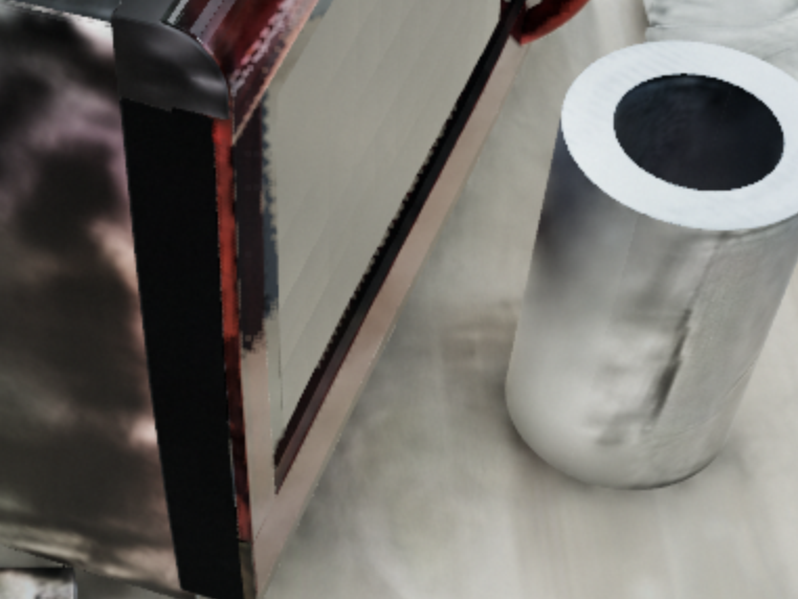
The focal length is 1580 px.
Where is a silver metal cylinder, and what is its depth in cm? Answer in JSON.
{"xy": [646, 235], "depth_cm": 55.7}
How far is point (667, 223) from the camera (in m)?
0.549
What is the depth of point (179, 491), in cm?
54.1
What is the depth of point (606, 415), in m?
0.637
